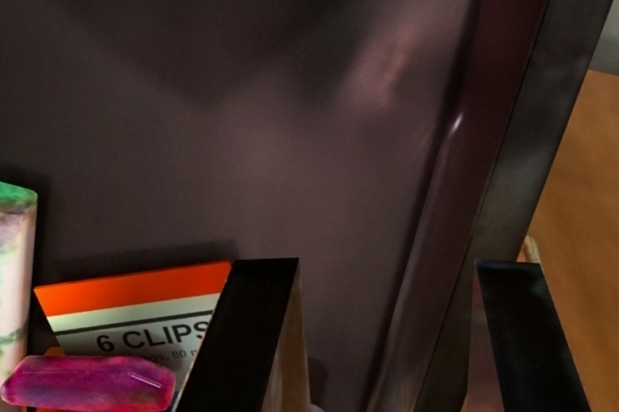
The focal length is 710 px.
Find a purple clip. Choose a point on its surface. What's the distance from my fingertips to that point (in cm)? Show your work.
Where the fingertips would meet: pixel (387, 332), depth ≈ 7.9 cm
Purple clip: pixel (56, 387), depth ≈ 24.7 cm
Forward = object depth - fingertip depth = 24.7 - 7.9 = 16.8 cm
Right of the fingertips ≈ -11.8 cm
Down from the fingertips ≈ 6.7 cm
Distance = √(forward² + right² + down²) = √(16.8² + (-11.8)² + 6.7²) = 21.6 cm
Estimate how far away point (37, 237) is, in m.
0.262
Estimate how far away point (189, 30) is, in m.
0.225
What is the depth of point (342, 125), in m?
0.241
